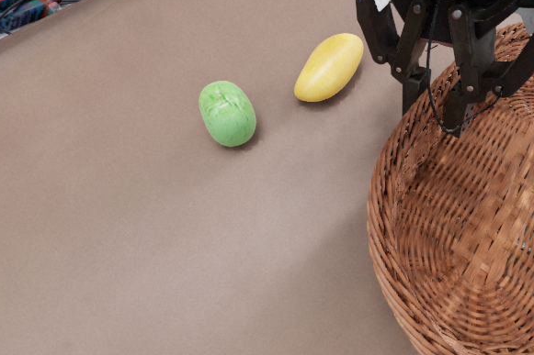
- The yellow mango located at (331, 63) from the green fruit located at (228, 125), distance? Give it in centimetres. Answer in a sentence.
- The segment joining the yellow mango located at (331, 63) and the green fruit located at (228, 125) has a length of 15.6 cm.
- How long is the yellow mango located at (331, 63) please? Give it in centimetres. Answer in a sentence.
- The estimated length of the yellow mango located at (331, 63) is 11.0 cm.
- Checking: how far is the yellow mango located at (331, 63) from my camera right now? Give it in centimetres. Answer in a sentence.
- The depth of the yellow mango located at (331, 63) is 38.6 cm.
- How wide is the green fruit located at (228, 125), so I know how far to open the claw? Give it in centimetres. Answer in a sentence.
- The green fruit located at (228, 125) is approximately 6.0 cm in width.
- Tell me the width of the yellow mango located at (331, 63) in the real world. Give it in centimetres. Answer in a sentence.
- The estimated width of the yellow mango located at (331, 63) is 6.2 cm.
